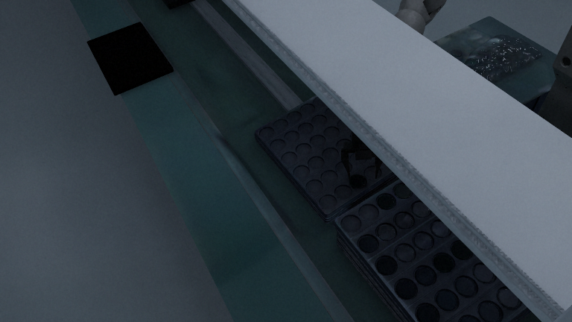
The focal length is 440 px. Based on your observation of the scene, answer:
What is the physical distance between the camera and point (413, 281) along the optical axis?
988 mm

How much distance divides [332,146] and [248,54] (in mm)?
638

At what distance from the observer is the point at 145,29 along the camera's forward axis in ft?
6.362

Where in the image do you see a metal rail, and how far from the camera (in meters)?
(252, 60), 1.753 meters

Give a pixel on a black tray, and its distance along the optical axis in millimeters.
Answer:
(370, 213), 1113 millimeters

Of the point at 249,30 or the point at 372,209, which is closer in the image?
the point at 372,209

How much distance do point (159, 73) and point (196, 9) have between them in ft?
1.545

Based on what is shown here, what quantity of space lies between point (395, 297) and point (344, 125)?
623mm

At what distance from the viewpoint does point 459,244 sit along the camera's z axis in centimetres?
102.8

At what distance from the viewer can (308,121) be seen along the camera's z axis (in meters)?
1.455

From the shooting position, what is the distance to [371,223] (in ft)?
3.576

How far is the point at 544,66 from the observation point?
1.769m

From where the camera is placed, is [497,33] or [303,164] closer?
[303,164]

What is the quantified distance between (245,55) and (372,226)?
989mm

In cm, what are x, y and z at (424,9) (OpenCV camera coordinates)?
(39.8, -43.6, 126.0)

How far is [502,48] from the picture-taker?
71.46 inches

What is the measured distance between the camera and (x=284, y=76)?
66.71 inches

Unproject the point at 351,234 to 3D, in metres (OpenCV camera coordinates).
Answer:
(0.162, 0.181, 1.078)

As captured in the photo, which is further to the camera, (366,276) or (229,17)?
(229,17)
